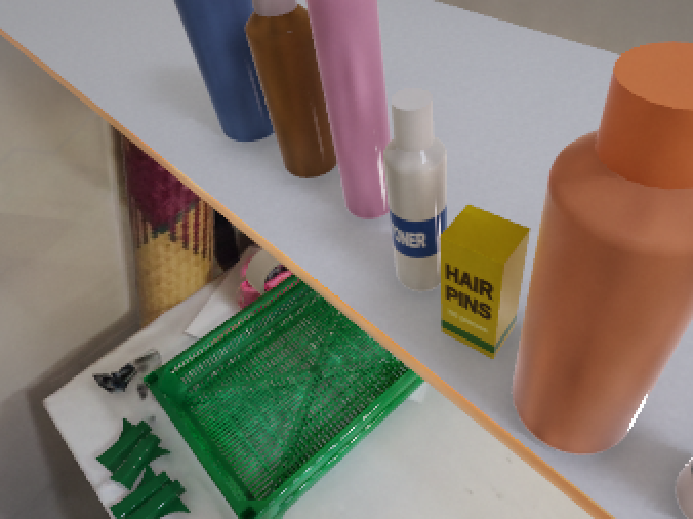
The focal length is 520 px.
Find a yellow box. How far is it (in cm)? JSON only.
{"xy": [482, 255], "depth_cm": 19.6}
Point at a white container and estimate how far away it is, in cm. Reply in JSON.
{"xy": [417, 269], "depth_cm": 25.5}
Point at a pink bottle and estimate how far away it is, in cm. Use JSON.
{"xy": [361, 161], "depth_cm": 27.7}
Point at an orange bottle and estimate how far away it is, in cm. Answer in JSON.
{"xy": [597, 267], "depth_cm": 13.2}
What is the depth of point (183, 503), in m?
0.713
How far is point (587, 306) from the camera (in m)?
0.144
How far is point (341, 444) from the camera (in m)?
0.682
